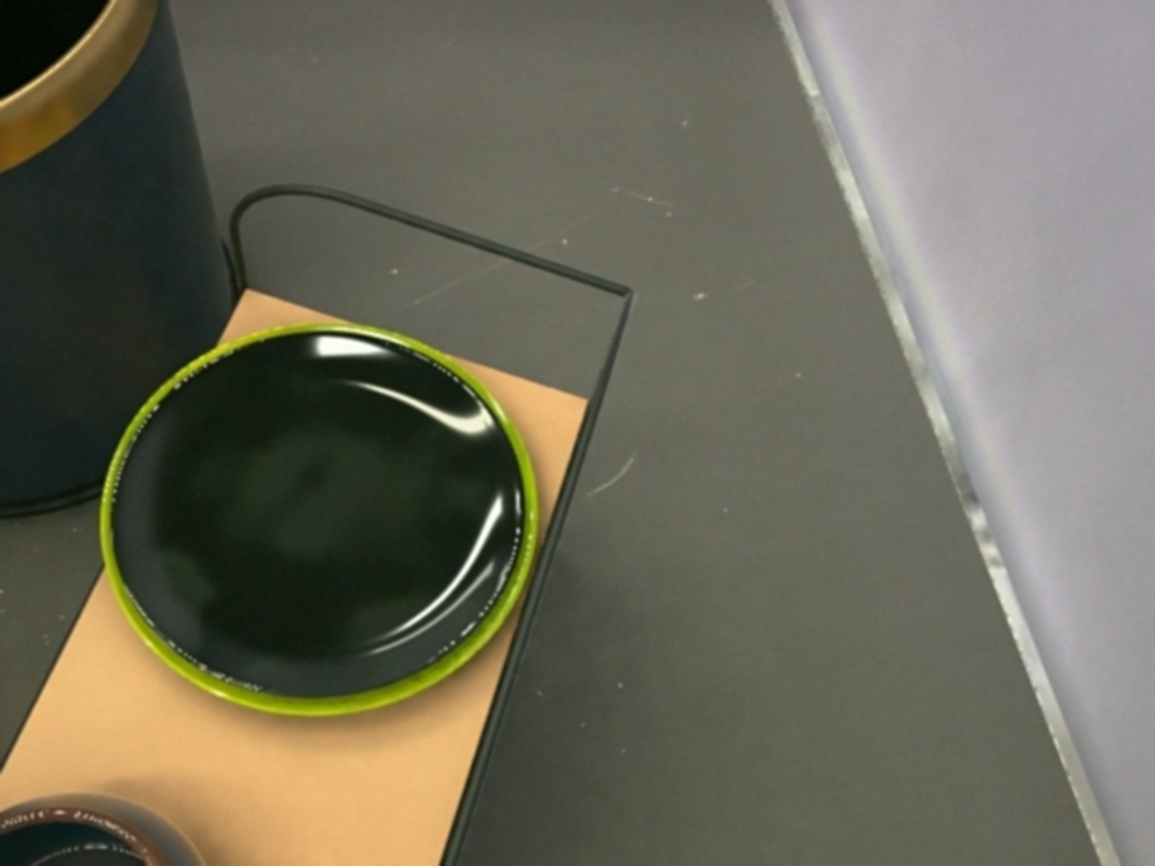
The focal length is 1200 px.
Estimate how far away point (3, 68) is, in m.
0.64
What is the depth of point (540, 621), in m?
0.64
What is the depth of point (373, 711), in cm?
43.4
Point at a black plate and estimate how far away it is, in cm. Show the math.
Pixel: (223, 496)
Endpoints: (110, 514), (525, 514)
Size in the image = 525 - 110 = 415 px
Real size ≈ 15.1 cm
Depth = focal length * real size / size in the image = 1200 * 15.1 / 415 = 43.7 cm
